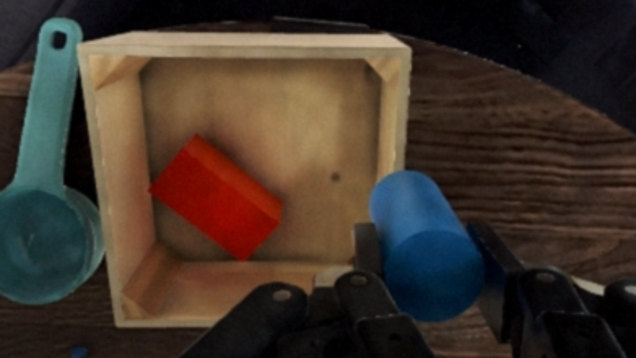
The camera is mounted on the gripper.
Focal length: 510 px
Measure longest side of the red block at (212, 192).
5.9 cm

Does the red block at (212, 192) have a width larger than 8 cm?
nope

